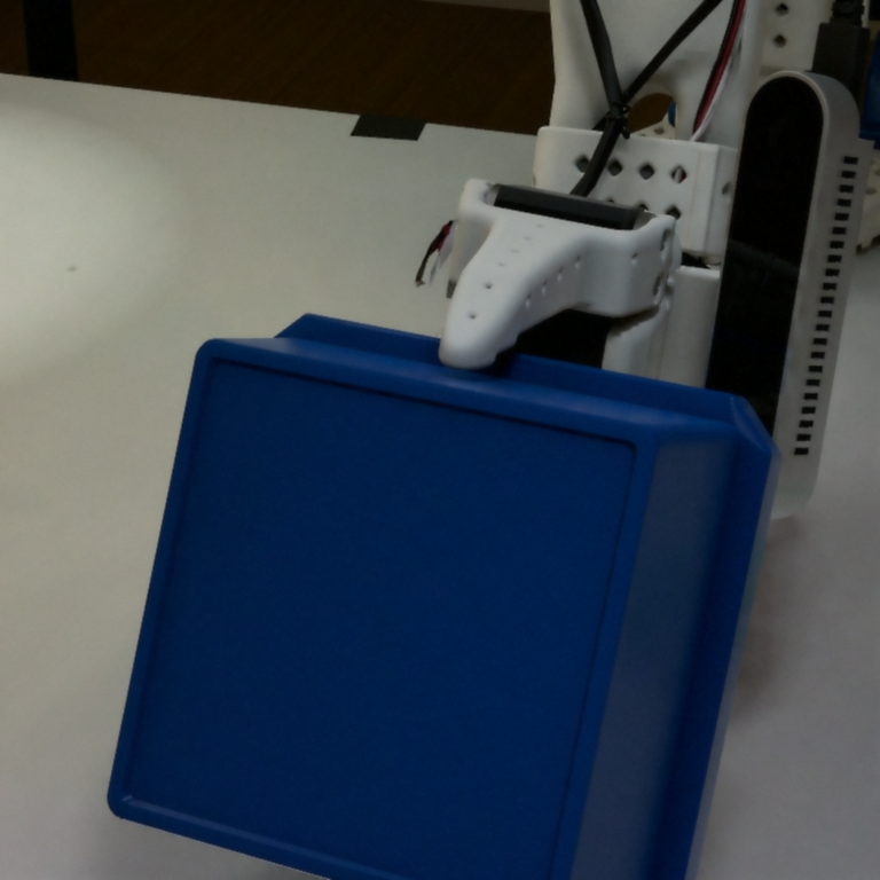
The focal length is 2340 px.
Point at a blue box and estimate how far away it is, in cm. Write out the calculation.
Pixel: (392, 598)
Endpoints: (153, 561), (736, 678)
Apparent span = √((736 - 153)² + (678 - 561)²) = 595 px
Real span ≈ 11.5 cm
Depth = focal length × real span / apparent span = 2340 × 11.5 / 595 = 45.2 cm
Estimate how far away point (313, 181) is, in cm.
84.4
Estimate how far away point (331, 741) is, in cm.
43.6
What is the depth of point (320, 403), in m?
0.441
